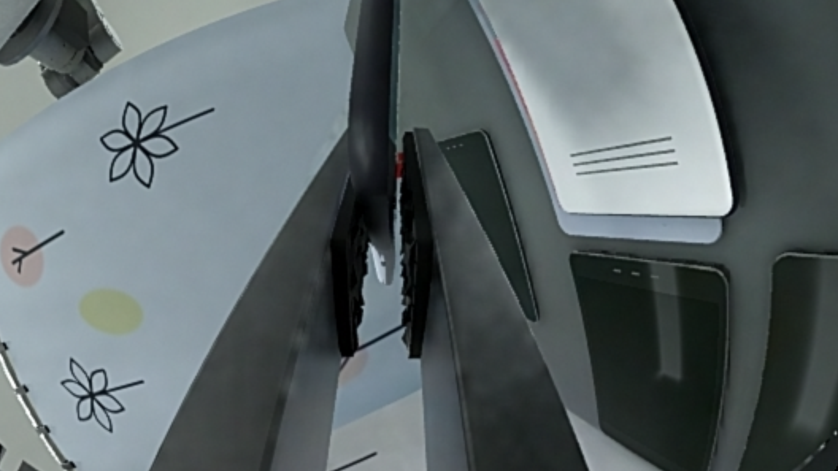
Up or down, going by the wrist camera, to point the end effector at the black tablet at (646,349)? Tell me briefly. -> Move down in the image.
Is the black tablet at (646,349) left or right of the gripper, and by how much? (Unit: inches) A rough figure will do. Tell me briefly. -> Should be 7 inches right.
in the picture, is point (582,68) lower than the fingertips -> No.
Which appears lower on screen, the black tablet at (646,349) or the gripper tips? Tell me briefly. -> The black tablet at (646,349) is lower in the photo.
